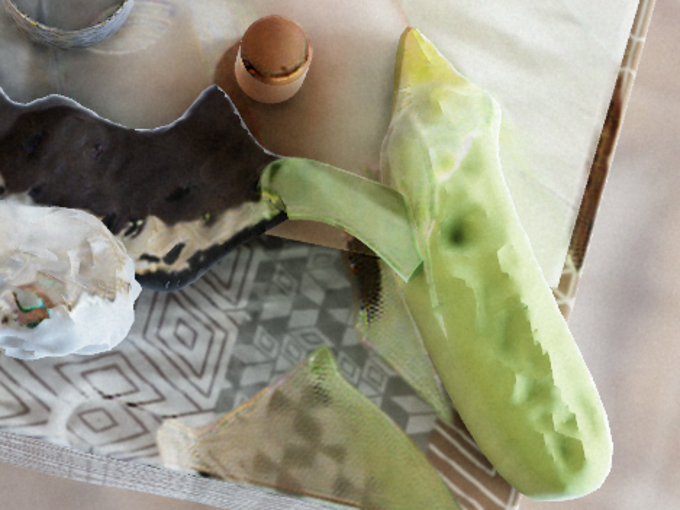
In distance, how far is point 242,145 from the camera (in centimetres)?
183.4

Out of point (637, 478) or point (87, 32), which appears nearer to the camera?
point (87, 32)

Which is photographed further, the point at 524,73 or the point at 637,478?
the point at 637,478

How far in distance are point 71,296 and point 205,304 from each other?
12.4 centimetres

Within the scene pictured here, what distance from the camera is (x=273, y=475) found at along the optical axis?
1853 mm

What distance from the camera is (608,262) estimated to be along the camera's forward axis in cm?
271.1

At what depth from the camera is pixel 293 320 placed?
6.130 ft

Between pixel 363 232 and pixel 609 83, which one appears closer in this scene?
pixel 363 232

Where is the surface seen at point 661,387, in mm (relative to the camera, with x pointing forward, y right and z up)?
(2699, 289, -119)

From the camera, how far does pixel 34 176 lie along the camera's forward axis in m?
1.806

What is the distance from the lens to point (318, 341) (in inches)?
73.54

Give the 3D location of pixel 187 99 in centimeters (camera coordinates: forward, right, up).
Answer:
(188.1, -9.5, 9.7)

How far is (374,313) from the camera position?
1.874 metres

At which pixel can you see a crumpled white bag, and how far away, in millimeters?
(7,257), 1769 millimeters

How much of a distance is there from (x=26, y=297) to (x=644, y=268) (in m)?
1.047

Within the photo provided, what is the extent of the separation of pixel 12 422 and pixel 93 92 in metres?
0.212

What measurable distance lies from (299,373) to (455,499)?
0.409 feet

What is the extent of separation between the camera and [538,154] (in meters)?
1.897
